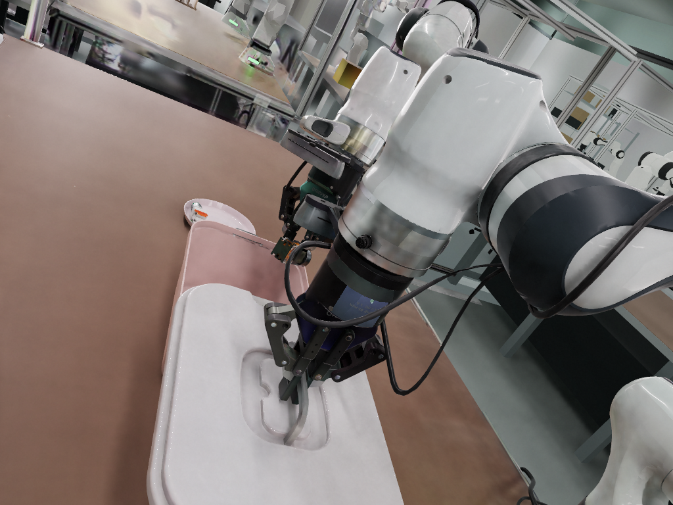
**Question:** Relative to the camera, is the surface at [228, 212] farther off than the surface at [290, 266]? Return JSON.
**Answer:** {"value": true}

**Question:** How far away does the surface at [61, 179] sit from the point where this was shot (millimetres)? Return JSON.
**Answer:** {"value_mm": 1116}

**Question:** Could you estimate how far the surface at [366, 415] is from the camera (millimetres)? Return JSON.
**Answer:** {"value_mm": 562}

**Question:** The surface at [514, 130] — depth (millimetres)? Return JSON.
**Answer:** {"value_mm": 373}

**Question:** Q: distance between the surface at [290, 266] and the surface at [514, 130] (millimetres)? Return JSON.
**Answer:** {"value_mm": 703}

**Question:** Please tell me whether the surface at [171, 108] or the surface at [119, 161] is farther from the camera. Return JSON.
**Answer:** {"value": "surface at [171, 108]"}

